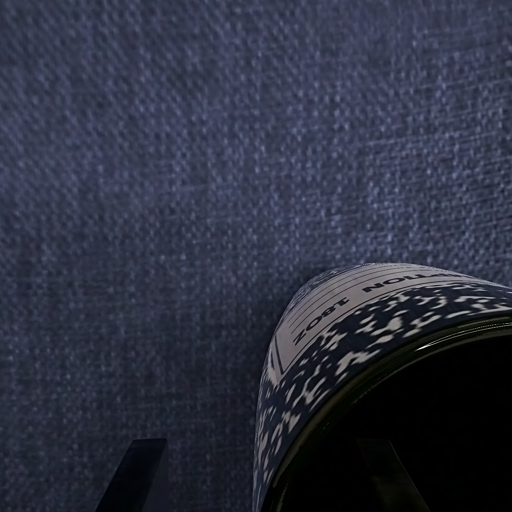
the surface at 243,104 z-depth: 22.7 cm
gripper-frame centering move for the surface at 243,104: left 0.7 cm, then up 10.1 cm
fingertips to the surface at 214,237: left 2.0 cm, then up 4.2 cm, then forward 13.3 cm
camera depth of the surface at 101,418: 24.2 cm
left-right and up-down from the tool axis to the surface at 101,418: left 7.4 cm, then down 4.4 cm
